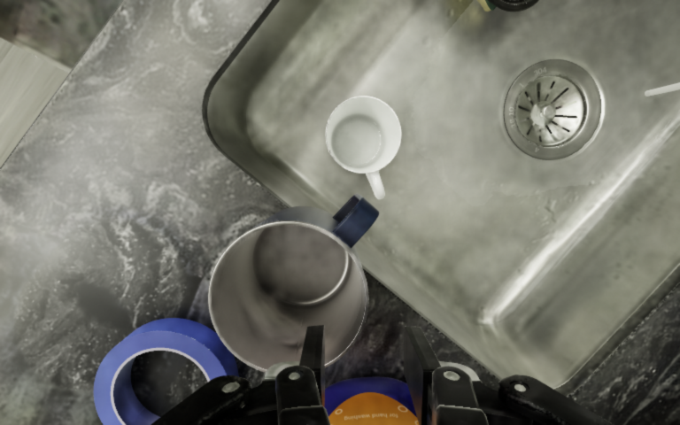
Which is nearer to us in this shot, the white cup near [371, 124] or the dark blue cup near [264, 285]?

the dark blue cup

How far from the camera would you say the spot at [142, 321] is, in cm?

30.6 centimeters

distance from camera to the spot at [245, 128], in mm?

401 millimeters

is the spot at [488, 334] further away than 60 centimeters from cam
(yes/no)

no

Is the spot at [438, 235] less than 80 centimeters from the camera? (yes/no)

yes

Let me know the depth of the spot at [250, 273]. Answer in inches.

11.0 inches

